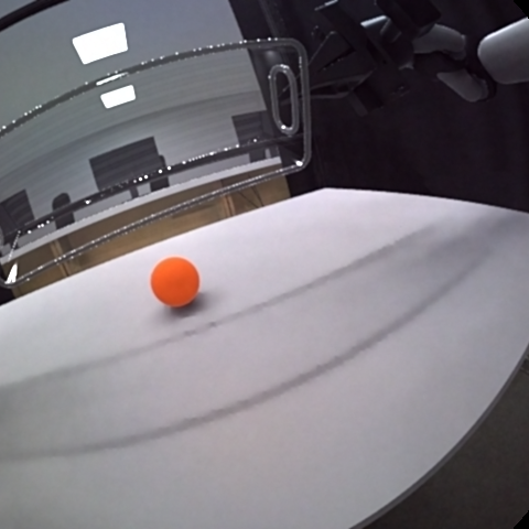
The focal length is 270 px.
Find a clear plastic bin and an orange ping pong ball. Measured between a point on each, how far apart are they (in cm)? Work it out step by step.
Clear plastic bin: at (76, 191), depth: about 20.2 cm
Orange ping pong ball: at (173, 287), depth: about 19.5 cm
Difference across the image: about 12.2 cm
Depth difference = 20.2 - 19.5 = 0.7 cm
Distance = sqrt(difference across the image^2 + depth difference^2) = sqrt(12.2^2 + 0.7^2) = 12.2 cm
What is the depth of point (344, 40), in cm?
14.3
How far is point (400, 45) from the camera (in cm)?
14.2
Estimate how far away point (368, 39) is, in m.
0.141
